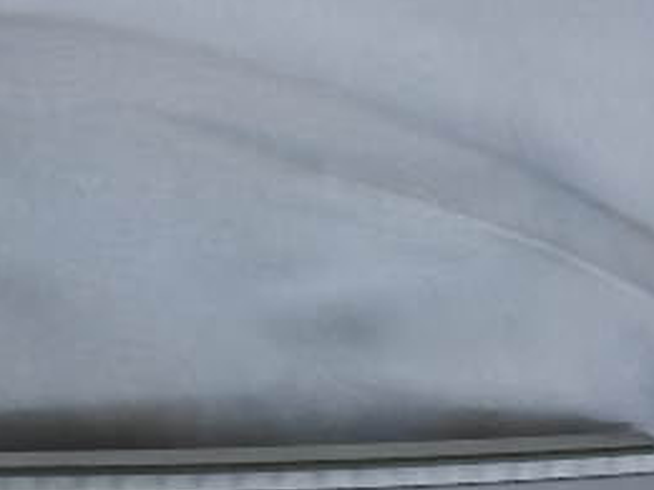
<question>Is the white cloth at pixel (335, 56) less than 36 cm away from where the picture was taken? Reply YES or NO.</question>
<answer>YES</answer>
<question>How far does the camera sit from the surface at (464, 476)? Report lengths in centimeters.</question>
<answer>~15.9 cm</answer>
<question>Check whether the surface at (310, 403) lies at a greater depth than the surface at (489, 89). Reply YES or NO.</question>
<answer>NO</answer>
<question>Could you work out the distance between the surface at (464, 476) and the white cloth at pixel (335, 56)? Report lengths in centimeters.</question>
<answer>~11.5 cm</answer>
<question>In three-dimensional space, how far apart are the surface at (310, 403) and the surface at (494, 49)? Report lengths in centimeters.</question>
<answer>~10.9 cm</answer>
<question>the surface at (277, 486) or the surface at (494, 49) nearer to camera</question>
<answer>The surface at (277, 486)</answer>
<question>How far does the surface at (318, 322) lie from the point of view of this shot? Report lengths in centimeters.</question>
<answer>~19.9 cm</answer>
